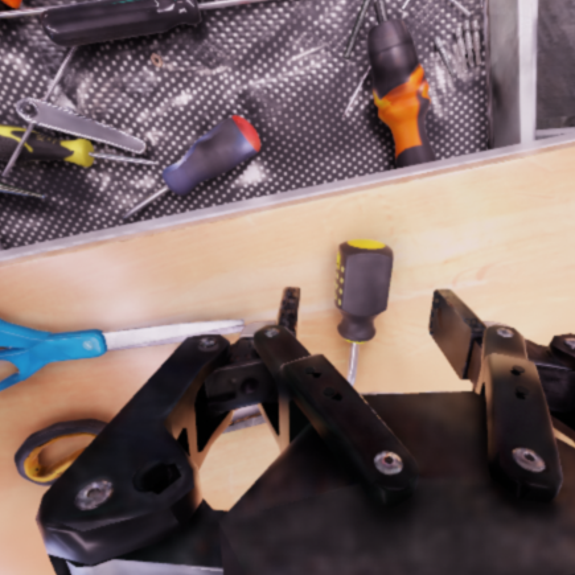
Query: please estimate depth for the spot at (233,82)
Result: 29.3cm
Query: please estimate depth for the spot at (229,38)
Result: 28.2cm
Query: please estimate depth for the spot at (526,283)
Result: 22.0cm
Query: please estimate depth for the spot at (448,242)
Result: 21.2cm
Query: please estimate depth for the spot at (1,335)
Result: 23.5cm
Query: please estimate depth for the spot at (530,537)
Result: 5.3cm
Query: Guess how far the spot at (0,509) is from the lens.
Result: 30.0cm
